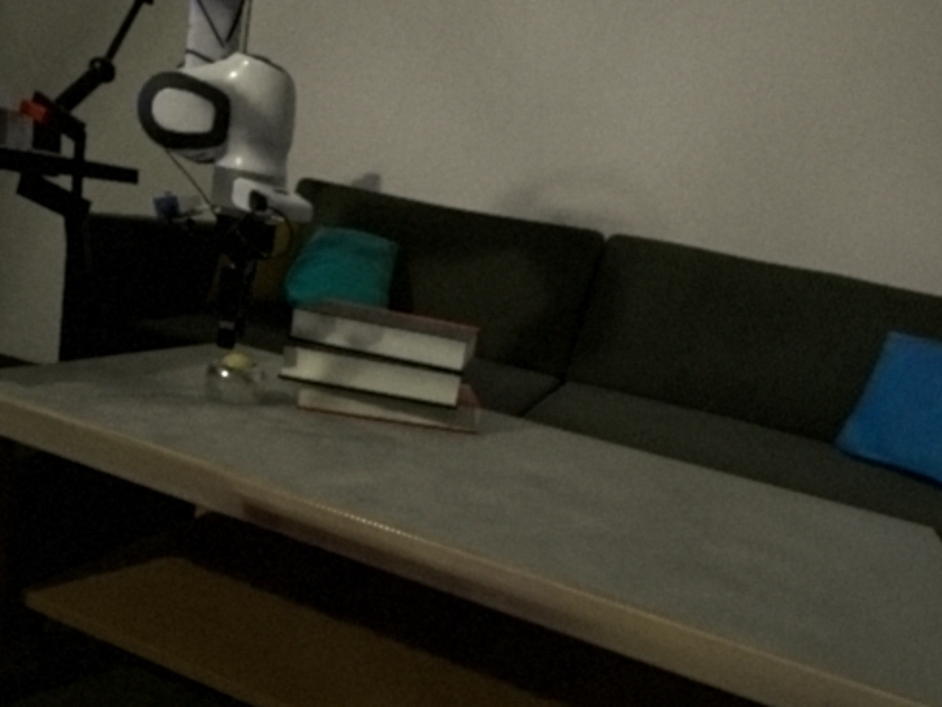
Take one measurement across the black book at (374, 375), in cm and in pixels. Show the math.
Real size ≈ 23.1 cm
Edges: (284, 359), (457, 390)
Size in pixels = √((457 - 284)² + (390 - 359)²) = 176 px
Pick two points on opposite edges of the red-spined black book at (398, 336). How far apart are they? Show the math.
Real size ≈ 25.4 cm
Edges: (293, 316), (474, 352)
Size in pixels = √((474 - 293)² + (352 - 316)²) = 185 px
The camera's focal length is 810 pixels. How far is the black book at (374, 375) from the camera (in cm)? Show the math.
Distance from the camera = focal length × real size / size in pixels = 810 × 23.1 / 176 = 106.3 cm
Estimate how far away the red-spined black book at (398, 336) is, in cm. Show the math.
Distance from the camera = focal length × real size / size in pixels = 810 × 25.4 / 185 = 111.2 cm
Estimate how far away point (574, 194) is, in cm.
205.0
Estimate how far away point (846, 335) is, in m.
1.689
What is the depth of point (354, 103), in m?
2.203
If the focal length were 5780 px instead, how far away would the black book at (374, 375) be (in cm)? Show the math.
Distance from the camera = focal length × real size / size in pixels = 5780 × 23.1 / 176 = 758.6 cm
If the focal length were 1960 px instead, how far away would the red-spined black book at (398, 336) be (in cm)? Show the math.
Distance from the camera = focal length × real size / size in pixels = 1960 × 25.4 / 185 = 269.1 cm
